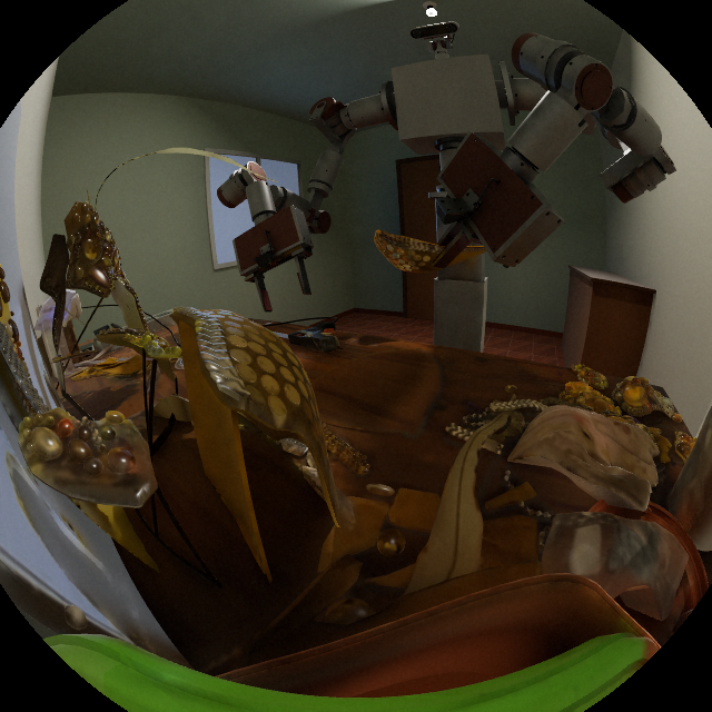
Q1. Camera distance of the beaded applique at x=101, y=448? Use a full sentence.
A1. By my estimate, the beaded applique at x=101, y=448 is 7.8 cm from the camera.

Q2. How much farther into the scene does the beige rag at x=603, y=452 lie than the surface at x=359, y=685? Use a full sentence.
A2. Along the depth axis, the beige rag at x=603, y=452 lies beyond the surface at x=359, y=685 by 9.7 cm.

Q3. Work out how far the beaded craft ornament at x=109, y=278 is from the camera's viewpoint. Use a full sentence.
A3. The photo places the beaded craft ornament at x=109, y=278 at a depth of 26.7 cm.

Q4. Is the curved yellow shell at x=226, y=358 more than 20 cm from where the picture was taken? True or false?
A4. False

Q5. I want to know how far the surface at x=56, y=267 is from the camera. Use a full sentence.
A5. Relative to the camera, the surface at x=56, y=267 sits at a depth of 20.2 cm.

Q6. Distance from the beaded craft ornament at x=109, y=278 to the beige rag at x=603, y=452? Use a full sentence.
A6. As the crow flies, the beige rag at x=603, y=452 to the beaded craft ornament at x=109, y=278 is 54.2 cm.

